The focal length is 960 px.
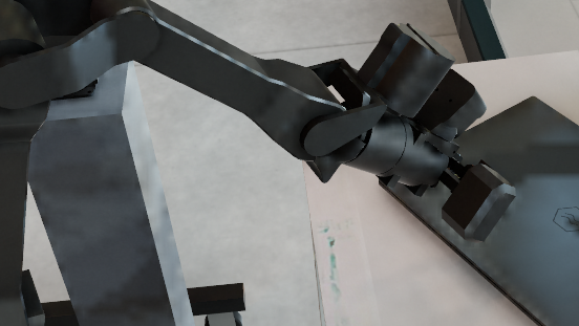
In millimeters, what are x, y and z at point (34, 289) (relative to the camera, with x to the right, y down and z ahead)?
(-207, 103, 786)

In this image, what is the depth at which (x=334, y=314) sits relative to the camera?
1.00 meters

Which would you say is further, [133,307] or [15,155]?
[133,307]

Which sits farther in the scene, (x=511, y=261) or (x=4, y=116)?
(x=511, y=261)

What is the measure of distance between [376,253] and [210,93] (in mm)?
410

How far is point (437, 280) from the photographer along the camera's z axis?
1.03 metres

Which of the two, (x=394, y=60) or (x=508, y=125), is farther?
(x=508, y=125)

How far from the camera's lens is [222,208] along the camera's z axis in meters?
2.21

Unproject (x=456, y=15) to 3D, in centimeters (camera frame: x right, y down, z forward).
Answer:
(46.5, -41.1, 265.7)

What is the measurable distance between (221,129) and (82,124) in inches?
49.10

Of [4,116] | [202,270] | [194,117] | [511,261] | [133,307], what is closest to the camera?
[4,116]

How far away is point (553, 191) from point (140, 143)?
0.54 meters

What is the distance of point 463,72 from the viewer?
1300 millimetres

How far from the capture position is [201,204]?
2.23 meters

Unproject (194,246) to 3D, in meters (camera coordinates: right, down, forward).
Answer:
(-0.209, 0.185, 2.129)

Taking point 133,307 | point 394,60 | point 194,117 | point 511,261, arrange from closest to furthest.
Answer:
point 394,60
point 511,261
point 133,307
point 194,117

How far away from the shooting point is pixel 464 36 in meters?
2.58

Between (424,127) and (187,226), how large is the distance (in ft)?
4.53

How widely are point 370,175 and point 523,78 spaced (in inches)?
10.94

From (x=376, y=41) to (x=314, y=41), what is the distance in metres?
0.17

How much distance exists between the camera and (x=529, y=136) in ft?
3.78

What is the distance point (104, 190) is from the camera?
1262 mm

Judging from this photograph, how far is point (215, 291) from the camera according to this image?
184.9cm
